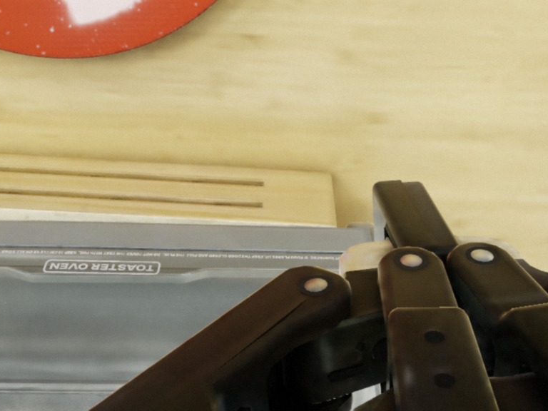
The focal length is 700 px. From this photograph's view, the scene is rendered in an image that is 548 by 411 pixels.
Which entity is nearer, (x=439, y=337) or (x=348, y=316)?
(x=439, y=337)

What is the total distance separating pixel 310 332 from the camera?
11.4 centimetres

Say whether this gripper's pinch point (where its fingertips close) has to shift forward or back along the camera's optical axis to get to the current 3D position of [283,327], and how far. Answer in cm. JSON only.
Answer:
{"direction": "back", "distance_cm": 6.1}

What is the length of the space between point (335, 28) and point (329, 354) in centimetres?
31.8

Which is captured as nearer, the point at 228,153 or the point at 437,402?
the point at 437,402

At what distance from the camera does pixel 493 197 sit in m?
0.470

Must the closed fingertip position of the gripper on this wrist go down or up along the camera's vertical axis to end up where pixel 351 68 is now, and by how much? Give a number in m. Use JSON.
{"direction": "up", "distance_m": 0.086}

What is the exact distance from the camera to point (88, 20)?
39.0 cm

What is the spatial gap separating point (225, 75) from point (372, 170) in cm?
11.5

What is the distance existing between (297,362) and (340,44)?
0.320 m

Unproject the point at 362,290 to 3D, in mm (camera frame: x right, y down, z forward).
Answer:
(16, 16, 129)

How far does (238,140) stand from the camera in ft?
1.475

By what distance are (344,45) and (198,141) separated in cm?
11.1

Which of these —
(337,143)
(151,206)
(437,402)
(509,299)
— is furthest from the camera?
(337,143)

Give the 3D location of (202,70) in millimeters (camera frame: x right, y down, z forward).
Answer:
(-43, -82, 425)

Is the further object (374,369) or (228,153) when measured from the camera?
(228,153)

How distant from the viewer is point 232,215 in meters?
0.409

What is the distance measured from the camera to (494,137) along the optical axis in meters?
0.446

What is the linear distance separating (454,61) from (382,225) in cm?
29.0

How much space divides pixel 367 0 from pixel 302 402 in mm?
318

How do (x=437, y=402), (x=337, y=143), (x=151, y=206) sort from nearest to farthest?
(x=437, y=402) → (x=151, y=206) → (x=337, y=143)

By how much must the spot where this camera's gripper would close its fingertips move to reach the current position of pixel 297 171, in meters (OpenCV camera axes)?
(-0.015, -0.025, 0.284)

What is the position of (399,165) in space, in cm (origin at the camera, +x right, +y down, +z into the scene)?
(8.3, -2.6, 45.8)

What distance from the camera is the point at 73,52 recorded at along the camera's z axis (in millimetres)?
395

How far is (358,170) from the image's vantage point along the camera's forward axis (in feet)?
1.510

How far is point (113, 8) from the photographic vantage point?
0.387 m

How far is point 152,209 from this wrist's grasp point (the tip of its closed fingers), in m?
0.257
